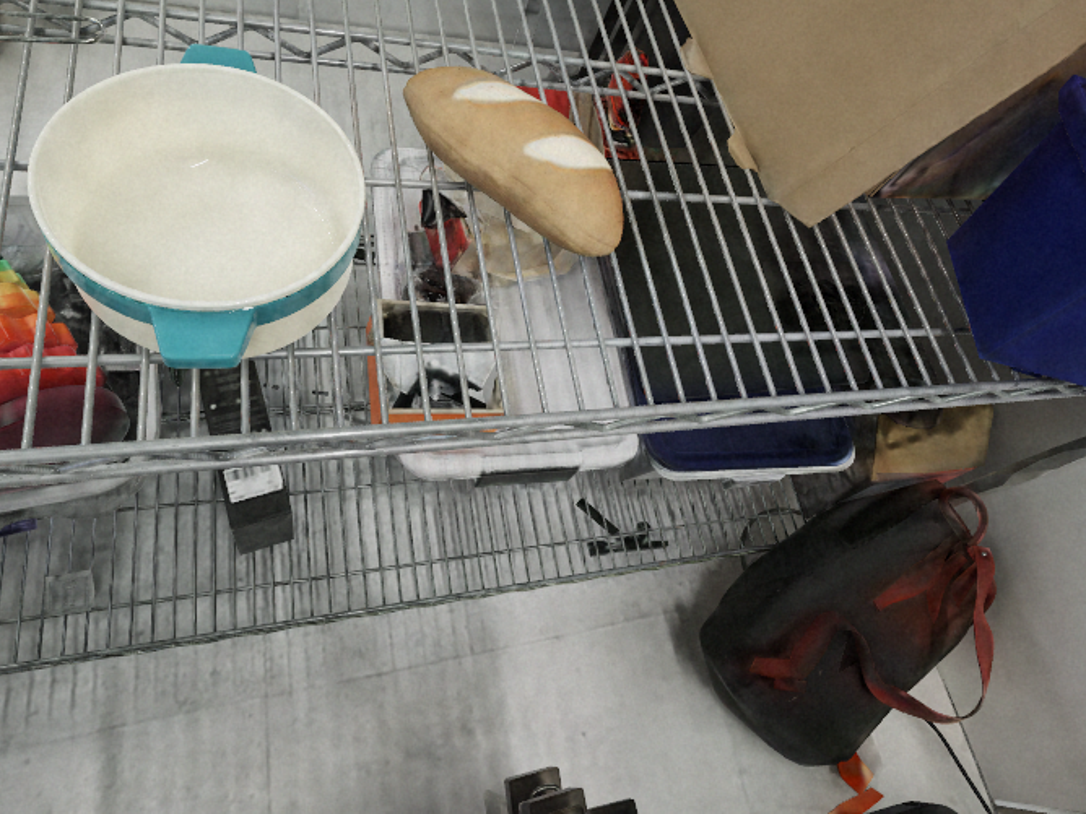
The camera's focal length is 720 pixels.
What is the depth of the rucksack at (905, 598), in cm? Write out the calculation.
True size ≈ 41.4 cm
Edge pixels: (756, 734), (988, 523)
Size in pixels = √((988 - 756)² + (734 - 523)²) = 314 px
Depth = focal length × true size / size in pixels = 720 × 41.4 / 314 = 94.9 cm
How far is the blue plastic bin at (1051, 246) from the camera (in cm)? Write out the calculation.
True size ≈ 18.1 cm
Edge pixels: (1064, 84), (1064, 380)
Size in pixels = 380 - 84 = 296 px
Depth = focal length × true size / size in pixels = 720 × 18.1 / 296 = 44.0 cm
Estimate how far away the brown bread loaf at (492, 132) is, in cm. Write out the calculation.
True size ≈ 13.9 cm
Edge pixels: (414, 75), (622, 226)
Size in pixels = √((622 - 414)² + (226 - 75)²) = 257 px
Depth = focal length × true size / size in pixels = 720 × 13.9 / 257 = 38.9 cm
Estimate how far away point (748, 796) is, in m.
1.012
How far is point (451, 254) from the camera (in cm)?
82.1
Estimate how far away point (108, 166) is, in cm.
33.0
